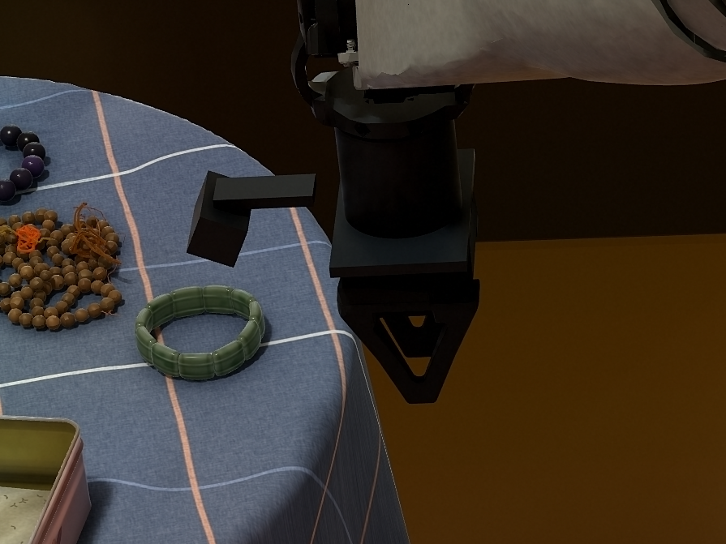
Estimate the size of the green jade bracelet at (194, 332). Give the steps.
Real span ≈ 6.9 cm
Edges: (135, 335), (265, 329)
Apparent span = √((265 − 135)² + (335 − 329)²) = 130 px
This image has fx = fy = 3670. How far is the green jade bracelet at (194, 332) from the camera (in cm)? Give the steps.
Depth = focal length × real span ÷ apparent span = 3670 × 6.9 ÷ 130 = 194.8 cm
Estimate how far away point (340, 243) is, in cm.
174.5
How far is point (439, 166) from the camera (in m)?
1.73
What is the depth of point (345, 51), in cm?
169.3
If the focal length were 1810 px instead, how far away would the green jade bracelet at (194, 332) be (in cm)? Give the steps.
Depth = focal length × real span ÷ apparent span = 1810 × 6.9 ÷ 130 = 96.1 cm
